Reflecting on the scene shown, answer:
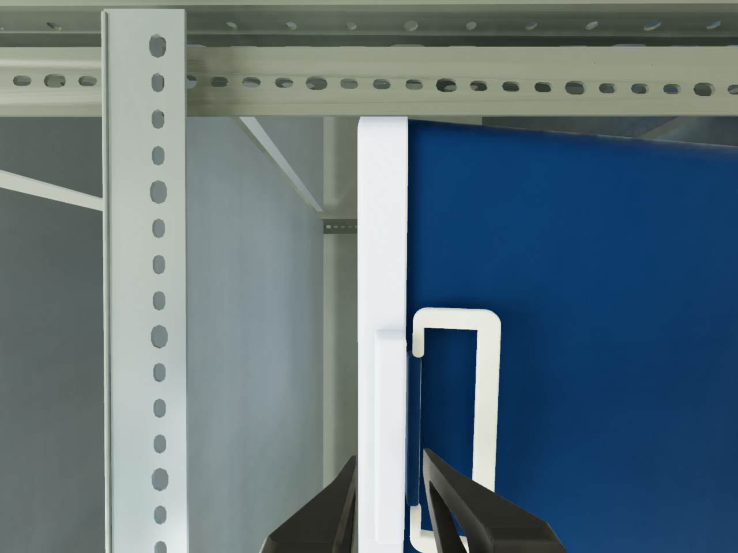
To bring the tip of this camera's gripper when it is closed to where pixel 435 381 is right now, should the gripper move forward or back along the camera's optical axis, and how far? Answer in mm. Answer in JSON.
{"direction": "forward", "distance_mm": 44}

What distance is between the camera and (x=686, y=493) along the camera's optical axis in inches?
8.23

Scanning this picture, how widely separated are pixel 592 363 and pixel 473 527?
0.550ft

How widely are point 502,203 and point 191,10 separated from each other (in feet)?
0.731

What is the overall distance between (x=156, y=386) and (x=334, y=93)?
19.1cm

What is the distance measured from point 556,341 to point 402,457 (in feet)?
0.417

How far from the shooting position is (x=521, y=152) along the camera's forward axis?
181mm

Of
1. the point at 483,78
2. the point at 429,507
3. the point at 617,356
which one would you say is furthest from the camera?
the point at 617,356

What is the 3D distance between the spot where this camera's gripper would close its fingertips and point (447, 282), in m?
0.109

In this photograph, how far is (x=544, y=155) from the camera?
0.182 metres

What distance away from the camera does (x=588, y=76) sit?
16.8cm

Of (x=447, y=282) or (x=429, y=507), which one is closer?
(x=429, y=507)

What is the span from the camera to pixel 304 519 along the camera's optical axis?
8.7cm

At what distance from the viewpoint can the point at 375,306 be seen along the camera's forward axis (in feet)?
0.591

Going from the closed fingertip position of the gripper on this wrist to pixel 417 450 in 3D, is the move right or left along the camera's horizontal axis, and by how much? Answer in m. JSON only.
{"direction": "right", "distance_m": 0.020}

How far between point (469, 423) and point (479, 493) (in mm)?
107

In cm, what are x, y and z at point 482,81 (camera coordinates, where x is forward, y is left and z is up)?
(16.8, -6.7, 11.5)

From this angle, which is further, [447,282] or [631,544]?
[631,544]

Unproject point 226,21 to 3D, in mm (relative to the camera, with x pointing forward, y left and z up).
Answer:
(178, 90, 160)

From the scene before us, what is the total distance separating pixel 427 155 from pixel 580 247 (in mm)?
119

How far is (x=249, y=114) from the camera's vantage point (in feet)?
0.542

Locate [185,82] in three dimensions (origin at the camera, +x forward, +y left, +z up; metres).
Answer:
(0.149, 0.096, 0.102)

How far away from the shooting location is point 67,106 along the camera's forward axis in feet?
0.545

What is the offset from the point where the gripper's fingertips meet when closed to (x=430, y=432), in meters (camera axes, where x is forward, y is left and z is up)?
(0.046, -0.031, -0.009)

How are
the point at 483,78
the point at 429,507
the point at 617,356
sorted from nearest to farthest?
the point at 429,507 < the point at 483,78 < the point at 617,356

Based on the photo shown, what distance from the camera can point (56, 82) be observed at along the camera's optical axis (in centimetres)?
19.6

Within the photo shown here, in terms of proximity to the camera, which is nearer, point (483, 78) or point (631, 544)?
point (483, 78)
